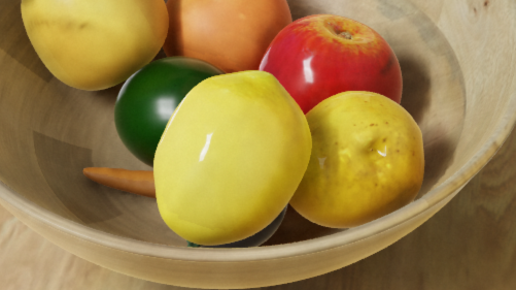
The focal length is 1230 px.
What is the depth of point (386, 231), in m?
0.538
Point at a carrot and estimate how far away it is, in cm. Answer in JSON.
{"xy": [121, 179], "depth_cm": 67.1}
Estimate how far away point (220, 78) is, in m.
0.563
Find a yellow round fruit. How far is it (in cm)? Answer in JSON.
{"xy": [104, 35], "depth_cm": 65.9}
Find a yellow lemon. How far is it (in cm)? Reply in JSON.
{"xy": [209, 150], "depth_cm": 54.5}
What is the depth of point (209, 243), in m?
0.568
